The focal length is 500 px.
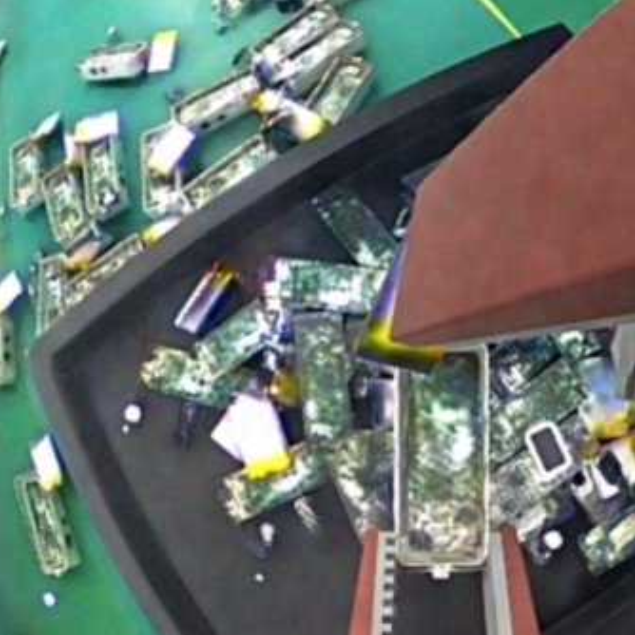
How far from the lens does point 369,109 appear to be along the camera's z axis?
7.73 inches

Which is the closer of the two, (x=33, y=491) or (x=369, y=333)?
(x=369, y=333)

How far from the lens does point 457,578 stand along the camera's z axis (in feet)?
0.558

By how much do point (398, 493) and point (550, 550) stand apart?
98 millimetres

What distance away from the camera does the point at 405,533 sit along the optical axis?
0.121 metres

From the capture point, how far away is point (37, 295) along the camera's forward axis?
0.278 m

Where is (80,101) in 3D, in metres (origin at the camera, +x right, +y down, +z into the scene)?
(-0.185, -0.162, 0.328)

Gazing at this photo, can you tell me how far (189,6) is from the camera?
0.328m

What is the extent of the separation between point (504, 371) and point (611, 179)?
166mm

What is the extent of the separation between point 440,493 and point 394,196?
0.135 metres

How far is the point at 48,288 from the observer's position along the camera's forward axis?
28.4cm

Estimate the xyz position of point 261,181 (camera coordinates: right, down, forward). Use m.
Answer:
(-0.024, -0.055, 0.199)

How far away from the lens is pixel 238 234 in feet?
0.702

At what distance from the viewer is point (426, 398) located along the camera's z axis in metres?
0.121

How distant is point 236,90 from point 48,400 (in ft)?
0.665

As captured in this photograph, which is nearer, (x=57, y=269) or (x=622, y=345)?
(x=622, y=345)

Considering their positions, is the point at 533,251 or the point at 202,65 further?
the point at 202,65

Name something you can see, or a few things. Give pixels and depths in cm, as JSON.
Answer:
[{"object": "open electronic assembly", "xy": [284, 37], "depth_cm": 28.8}, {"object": "board", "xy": [307, 375], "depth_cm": 18.2}]
